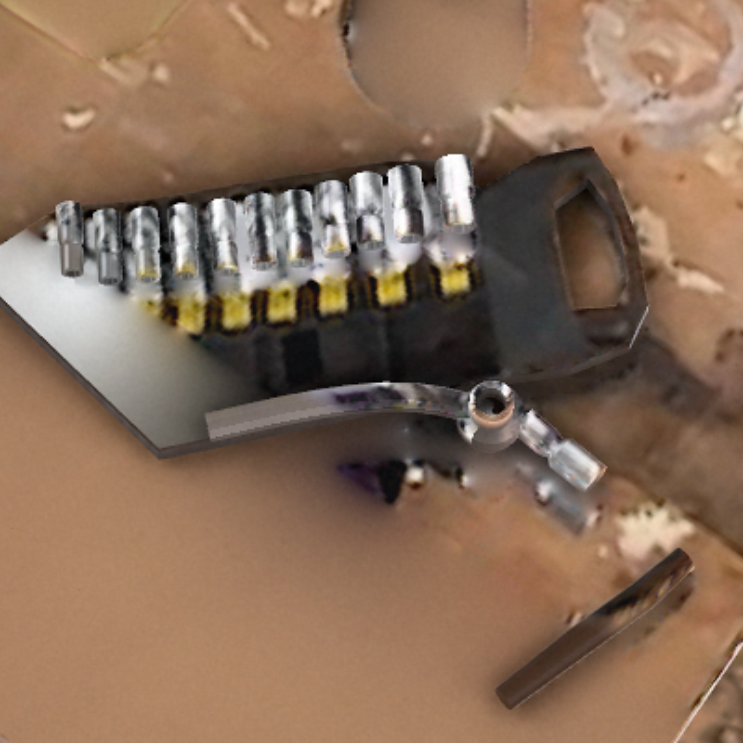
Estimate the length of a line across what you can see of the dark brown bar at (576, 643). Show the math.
True size ≈ 10.6 cm
Opposite edges: (501, 701), (690, 557)
Size in the image = sqrt((690 - 501)^2 + (701 - 557)^2) = 238 px
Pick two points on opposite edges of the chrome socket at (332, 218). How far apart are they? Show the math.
True size ≈ 3.6 cm
Opposite edges: (330, 180), (336, 260)
Size in the image = sqrt((336 - 330)^2 + (260 - 180)^2) = 80 px
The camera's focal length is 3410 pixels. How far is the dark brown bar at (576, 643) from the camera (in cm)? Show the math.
Depth = focal length * true size / size in the image = 3410 * 10.6 / 238 = 151.9 cm
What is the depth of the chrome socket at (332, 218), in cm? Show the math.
Depth = focal length * true size / size in the image = 3410 * 3.6 / 80 = 153.4 cm
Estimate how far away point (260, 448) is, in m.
1.527
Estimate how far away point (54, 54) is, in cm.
159.7
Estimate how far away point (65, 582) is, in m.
1.502
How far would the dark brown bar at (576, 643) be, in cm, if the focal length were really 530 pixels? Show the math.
Depth = focal length * true size / size in the image = 530 * 10.6 / 238 = 23.6 cm
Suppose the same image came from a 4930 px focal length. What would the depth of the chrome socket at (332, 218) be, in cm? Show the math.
Depth = focal length * true size / size in the image = 4930 * 3.6 / 80 = 221.8 cm
